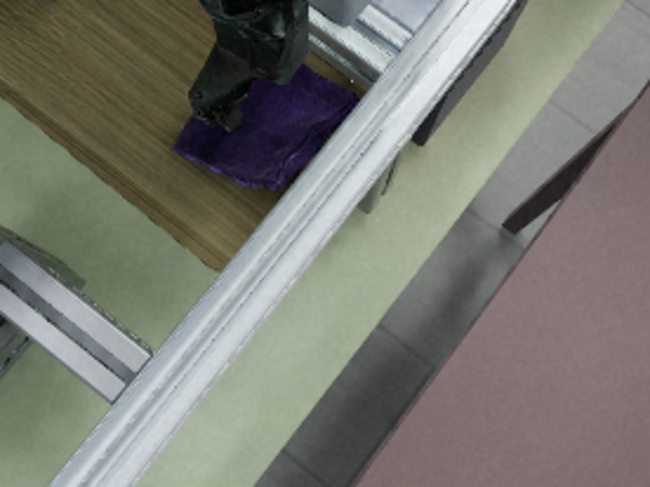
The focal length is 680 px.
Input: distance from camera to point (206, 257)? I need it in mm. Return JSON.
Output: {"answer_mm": 476}
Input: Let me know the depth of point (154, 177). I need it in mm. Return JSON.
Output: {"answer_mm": 489}
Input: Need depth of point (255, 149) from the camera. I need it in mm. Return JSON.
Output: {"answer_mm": 475}
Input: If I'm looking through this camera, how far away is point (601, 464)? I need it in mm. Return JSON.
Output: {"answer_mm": 575}
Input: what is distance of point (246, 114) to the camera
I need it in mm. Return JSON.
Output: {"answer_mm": 487}
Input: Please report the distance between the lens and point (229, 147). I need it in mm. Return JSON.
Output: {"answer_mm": 482}
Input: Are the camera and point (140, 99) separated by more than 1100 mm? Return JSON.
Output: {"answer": false}
